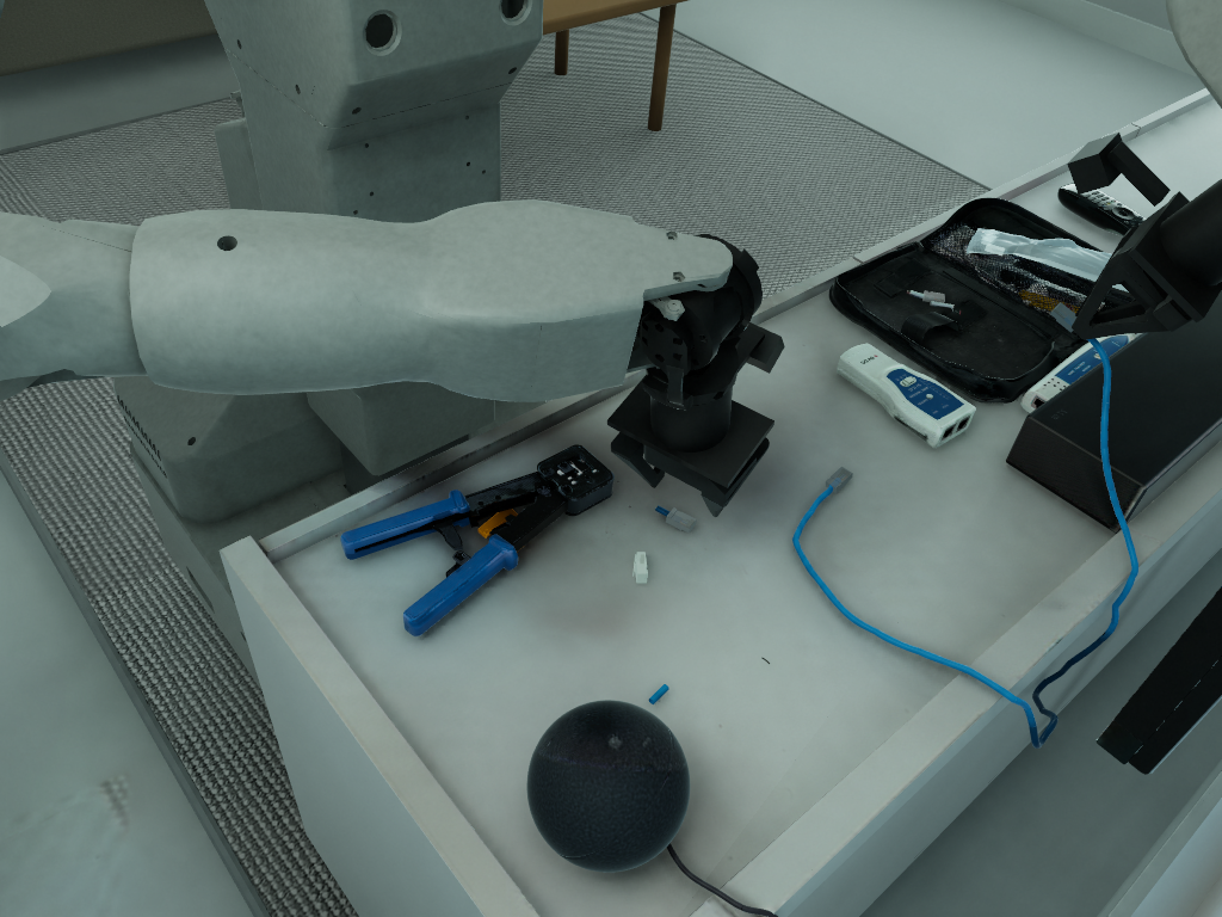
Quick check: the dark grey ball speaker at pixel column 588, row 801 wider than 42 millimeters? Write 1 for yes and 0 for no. 1
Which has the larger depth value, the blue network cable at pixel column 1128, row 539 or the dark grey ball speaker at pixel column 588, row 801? blue network cable
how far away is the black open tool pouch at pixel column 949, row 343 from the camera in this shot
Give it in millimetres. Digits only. 1009
